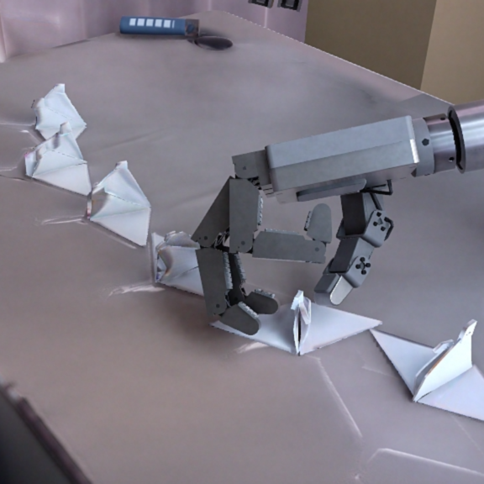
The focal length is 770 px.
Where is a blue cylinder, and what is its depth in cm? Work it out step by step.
Pixel: (139, 24)
Opposite edges: (120, 24), (184, 27)
Size in the image = √((184 - 120)² + (27 - 24)²) = 64 px
Real size ≈ 10.2 cm
Depth = focal length × real size / size in the image = 770 × 10.2 / 64 = 122.7 cm
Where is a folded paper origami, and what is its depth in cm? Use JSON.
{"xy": [336, 325], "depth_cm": 63.4}
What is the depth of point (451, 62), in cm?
230.7
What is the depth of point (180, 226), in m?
0.763
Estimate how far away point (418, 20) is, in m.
2.203
